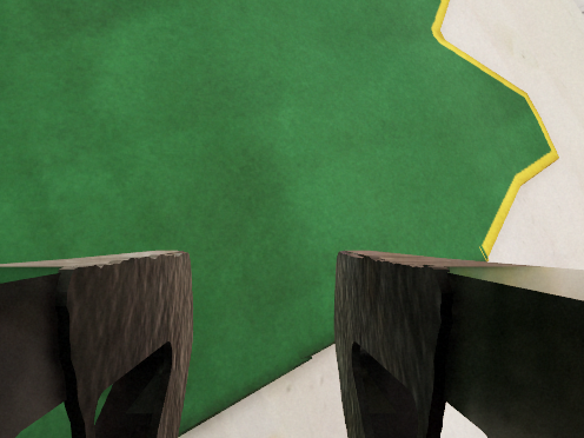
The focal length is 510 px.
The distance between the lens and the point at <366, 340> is 6 cm.
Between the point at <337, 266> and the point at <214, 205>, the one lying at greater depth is the point at <214, 205>.
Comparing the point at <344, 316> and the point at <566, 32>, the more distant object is the point at <566, 32>.
